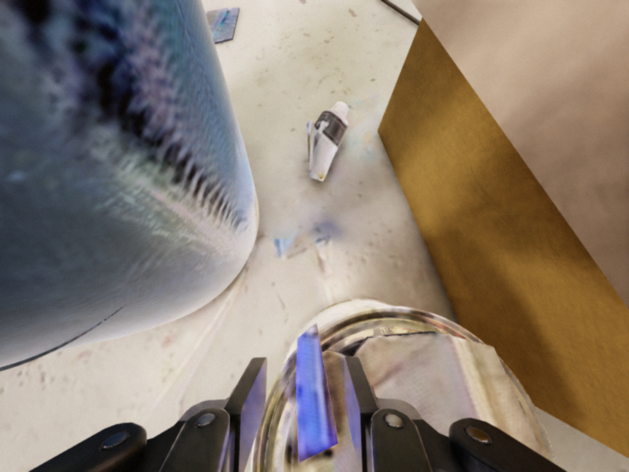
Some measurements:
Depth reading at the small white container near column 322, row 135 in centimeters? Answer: 21.9 centimetres
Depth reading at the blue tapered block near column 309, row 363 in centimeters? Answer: 10.5 centimetres
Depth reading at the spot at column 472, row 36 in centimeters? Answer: 7.7 centimetres
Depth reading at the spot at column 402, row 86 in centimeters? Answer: 18.4 centimetres
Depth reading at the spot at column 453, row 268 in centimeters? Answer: 18.5 centimetres
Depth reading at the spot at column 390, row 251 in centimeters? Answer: 21.7 centimetres
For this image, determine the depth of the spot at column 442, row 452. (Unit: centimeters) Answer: 5.1 centimetres
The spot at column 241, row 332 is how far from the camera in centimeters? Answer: 20.0 centimetres
